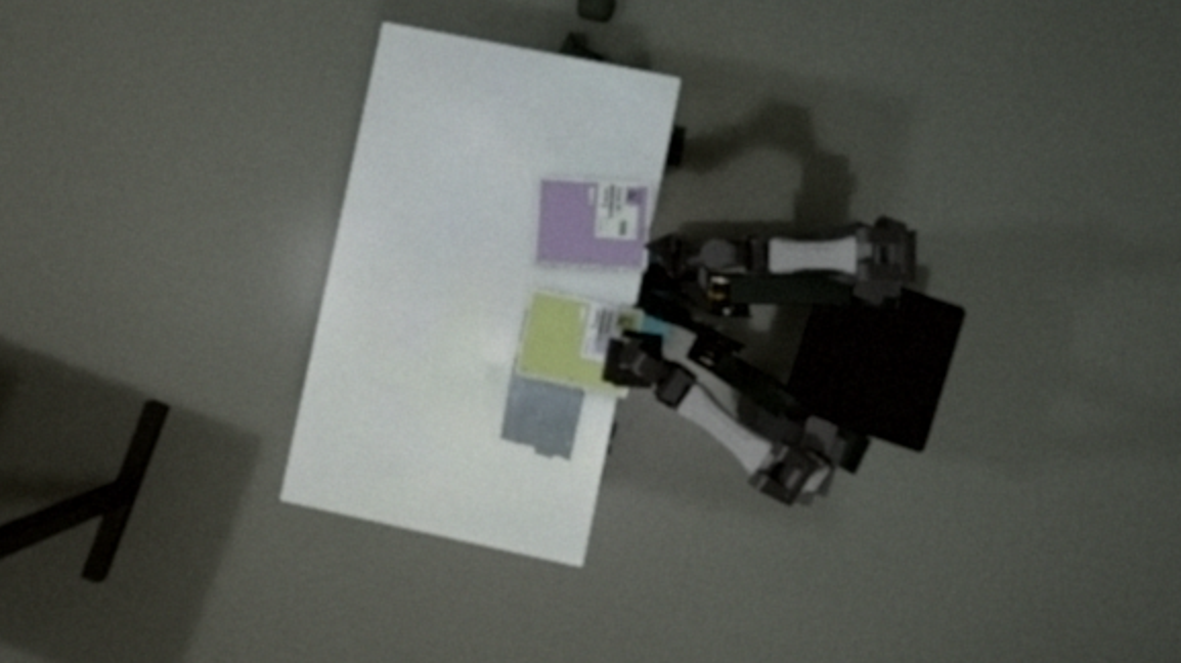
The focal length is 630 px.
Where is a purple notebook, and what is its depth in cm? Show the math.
Pixel: (590, 213)
Endpoints: (536, 221), (648, 228)
Size in the image = sqrt((648 - 536)^2 + (228 - 221)^2) = 112 px
True size: about 25.9 cm
Distance from the camera = focal length * true size / size in the image = 630 * 25.9 / 112 = 145.7 cm
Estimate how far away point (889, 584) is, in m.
2.123
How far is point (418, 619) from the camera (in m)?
2.170
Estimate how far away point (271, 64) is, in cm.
225.5
